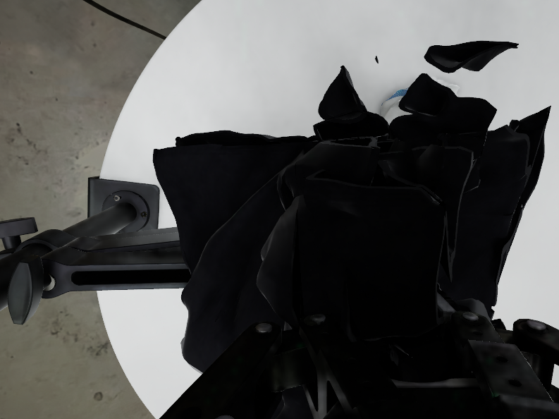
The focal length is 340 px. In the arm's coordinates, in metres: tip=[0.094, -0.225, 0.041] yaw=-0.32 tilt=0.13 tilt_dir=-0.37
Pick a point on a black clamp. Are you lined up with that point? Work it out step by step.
Black clamp: at (44, 274)
Where the gripper would land: (315, 227)
Error right in the picture: about -0.175 m
Error up in the picture: about -0.003 m
Picture right, in the arm's axes = (cos(yaw), sin(yaw)) = (cos(-0.32), sin(-0.32)) = (0.949, -0.315)
Picture up, in the arm's axes = (-sin(yaw), cos(yaw)) = (0.315, 0.949)
Move = error right * picture right + error up * picture up = -0.175 * (0.949, -0.315) + (-0.003) * (0.315, 0.949) = (-0.167, 0.052) m
Goal = tip + move = (0.094, -0.225) + (-0.167, 0.052) = (-0.073, -0.173) m
Length of the move = sqrt((-0.167)^2 + 0.052^2) = 0.175 m
Lined up (within 0.02 m)? 0.175 >= 0.02, so no
